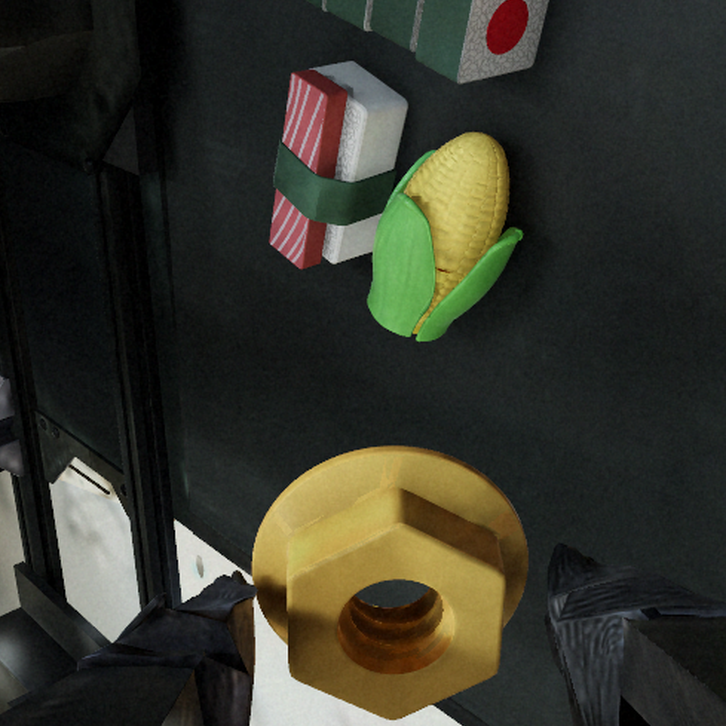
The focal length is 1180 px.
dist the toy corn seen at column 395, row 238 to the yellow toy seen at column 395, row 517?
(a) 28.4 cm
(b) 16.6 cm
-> (a) 28.4 cm
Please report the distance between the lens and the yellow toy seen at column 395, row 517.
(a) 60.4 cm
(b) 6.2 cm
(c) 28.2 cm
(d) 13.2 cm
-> (d) 13.2 cm
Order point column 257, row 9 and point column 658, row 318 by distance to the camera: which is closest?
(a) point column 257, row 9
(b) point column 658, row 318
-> (b) point column 658, row 318
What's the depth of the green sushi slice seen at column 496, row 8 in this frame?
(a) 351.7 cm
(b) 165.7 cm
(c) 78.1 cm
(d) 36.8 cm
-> (d) 36.8 cm
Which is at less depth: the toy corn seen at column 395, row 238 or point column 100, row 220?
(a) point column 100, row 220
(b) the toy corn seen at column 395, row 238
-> (b) the toy corn seen at column 395, row 238
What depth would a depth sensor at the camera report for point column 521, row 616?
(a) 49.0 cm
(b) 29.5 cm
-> (a) 49.0 cm
